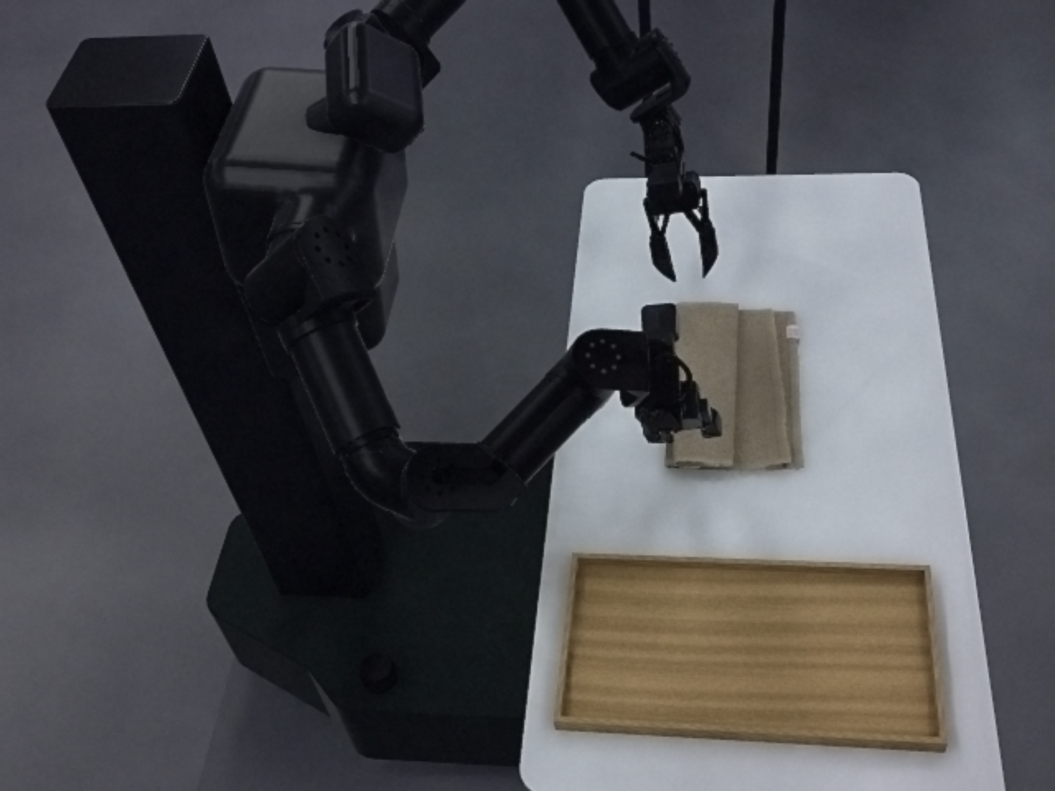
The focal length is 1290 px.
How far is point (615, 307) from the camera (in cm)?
217.0
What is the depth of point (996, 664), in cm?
252.8
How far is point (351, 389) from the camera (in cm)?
148.7
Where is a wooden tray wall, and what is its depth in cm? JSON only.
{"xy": [742, 566], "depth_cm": 178.9}
